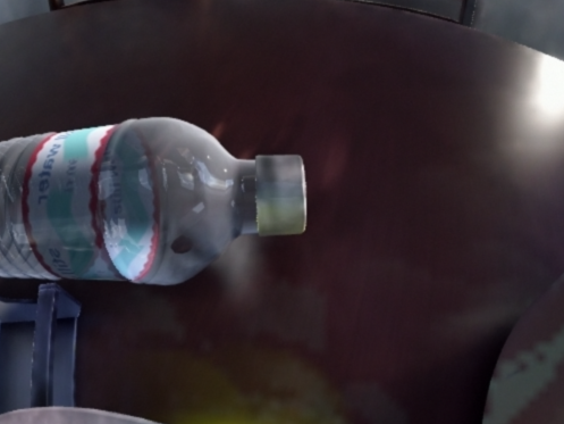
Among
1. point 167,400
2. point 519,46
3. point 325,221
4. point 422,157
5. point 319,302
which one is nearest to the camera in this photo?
point 167,400

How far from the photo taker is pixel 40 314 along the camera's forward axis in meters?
0.095

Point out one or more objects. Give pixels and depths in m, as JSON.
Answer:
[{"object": "clear plastic bottle", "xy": [111, 212], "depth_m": 0.093}]

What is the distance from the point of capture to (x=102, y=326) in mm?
125

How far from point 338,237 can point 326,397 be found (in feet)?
0.230

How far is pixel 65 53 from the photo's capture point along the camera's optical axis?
0.956ft

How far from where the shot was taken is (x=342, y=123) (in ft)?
0.655

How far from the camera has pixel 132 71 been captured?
0.249 m

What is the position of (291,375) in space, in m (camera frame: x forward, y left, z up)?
(0.116, -0.004, -0.060)

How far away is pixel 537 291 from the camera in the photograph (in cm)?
13.0

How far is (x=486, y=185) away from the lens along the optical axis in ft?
0.558

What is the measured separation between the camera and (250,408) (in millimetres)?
108

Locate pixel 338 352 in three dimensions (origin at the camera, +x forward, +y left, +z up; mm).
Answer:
(121, -22, -54)

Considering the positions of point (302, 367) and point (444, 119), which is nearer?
point (302, 367)

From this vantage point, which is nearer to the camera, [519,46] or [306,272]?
[306,272]

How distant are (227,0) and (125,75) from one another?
184 millimetres

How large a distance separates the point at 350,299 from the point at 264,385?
1.91 inches

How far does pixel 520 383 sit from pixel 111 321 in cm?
15.4
